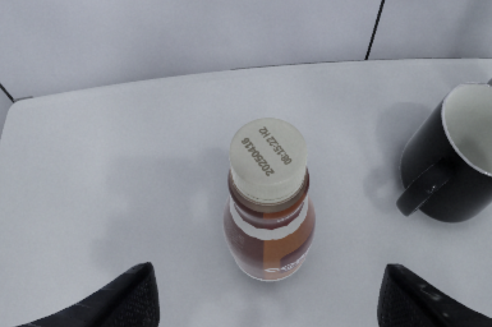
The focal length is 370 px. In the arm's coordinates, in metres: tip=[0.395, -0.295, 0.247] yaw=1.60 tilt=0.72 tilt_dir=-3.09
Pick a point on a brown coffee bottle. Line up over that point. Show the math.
Brown coffee bottle: pixel (263, 249)
Going straight down, the gripper lands at: (270, 315)
Error right in the picture ≈ -0.003 m
Error up in the picture ≈ 0.031 m
Picture right, in the arm's axes = (cos(yaw), sin(yaw)) = (cos(1.60), sin(1.60)) = (-0.029, 1.000)
Picture up, in the arm's axes = (-sin(yaw), cos(yaw)) = (-1.000, -0.029)
Move = error right × picture right + error up × picture up = -0.003 × (-0.029, 1.000) + 0.031 × (-1.000, -0.029) = (-0.031, -0.004) m
New position = tip + move = (0.395, -0.295) + (-0.031, -0.004) = (0.364, -0.299) m
Length of the move = √((-0.031)² + (-0.004)²) = 0.031 m
Lined up already (within 0.02 m)? 0.031 ≥ 0.02, so no
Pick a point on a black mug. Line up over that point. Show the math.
Black mug: pixel (441, 166)
Going straight down, the gripper lands at: (270, 315)
Error right in the picture ≈ 0.118 m
Error up in the picture ≈ 0.090 m
Picture right, in the arm's axes = (cos(yaw), sin(yaw)) = (cos(1.60), sin(1.60)) = (-0.029, 1.000)
Picture up, in the arm's axes = (-sin(yaw), cos(yaw)) = (-1.000, -0.029)
Move = error right × picture right + error up × picture up = 0.118 × (-0.029, 1.000) + 0.090 × (-1.000, -0.029) = (-0.093, 0.115) m
New position = tip + move = (0.395, -0.295) + (-0.093, 0.115) = (0.302, -0.180) m
Length of the move = √((-0.093)² + 0.115²) = 0.148 m
Lined up already (within 0.02 m)? 0.148 ≥ 0.02, so no
